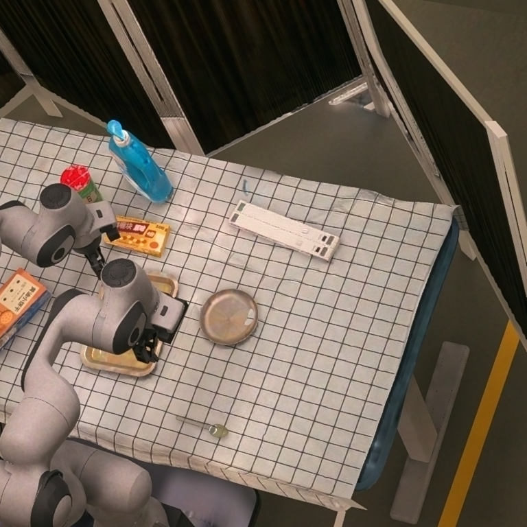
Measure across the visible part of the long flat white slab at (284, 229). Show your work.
True size: about 6.4 cm
Opposite edges: (279, 244), (289, 218)
Apparent size = sqrt((289 - 279)^2 + (244 - 218)^2) = 28 px
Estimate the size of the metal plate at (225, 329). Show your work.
True size: about 13.8 cm
Opposite edges: (207, 338), (250, 295)
Apparent size = sqrt((250 - 207)^2 + (338 - 295)^2) = 61 px
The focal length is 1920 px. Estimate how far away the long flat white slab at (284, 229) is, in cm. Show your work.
Distance = focal length * true size / apparent size = 1920 * 6.4 / 28 = 438.9 cm
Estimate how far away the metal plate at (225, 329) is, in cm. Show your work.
Distance = focal length * true size / apparent size = 1920 * 13.8 / 61 = 434.4 cm
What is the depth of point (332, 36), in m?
4.897
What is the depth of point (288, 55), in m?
4.889
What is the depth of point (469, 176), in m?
3.998
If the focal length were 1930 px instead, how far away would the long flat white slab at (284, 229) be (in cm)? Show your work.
Distance = focal length * true size / apparent size = 1930 * 6.4 / 28 = 441.1 cm
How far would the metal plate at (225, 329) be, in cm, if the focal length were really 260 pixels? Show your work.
Distance = focal length * true size / apparent size = 260 * 13.8 / 61 = 58.8 cm
